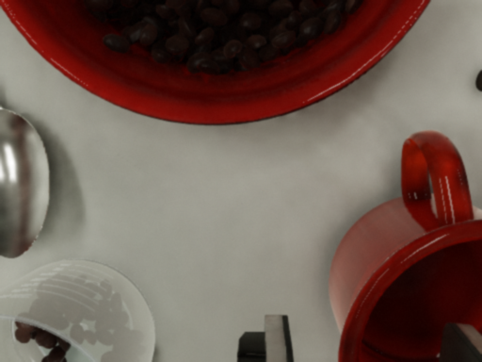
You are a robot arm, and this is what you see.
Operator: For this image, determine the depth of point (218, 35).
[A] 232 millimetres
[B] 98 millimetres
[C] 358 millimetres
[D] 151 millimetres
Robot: A
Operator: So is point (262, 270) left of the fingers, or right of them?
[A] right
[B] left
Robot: B
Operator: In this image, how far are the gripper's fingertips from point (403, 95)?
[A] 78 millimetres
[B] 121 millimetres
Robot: B
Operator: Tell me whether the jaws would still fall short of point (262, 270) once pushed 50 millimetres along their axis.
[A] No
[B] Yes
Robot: B
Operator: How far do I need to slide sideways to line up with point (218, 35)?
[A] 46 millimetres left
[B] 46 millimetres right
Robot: A
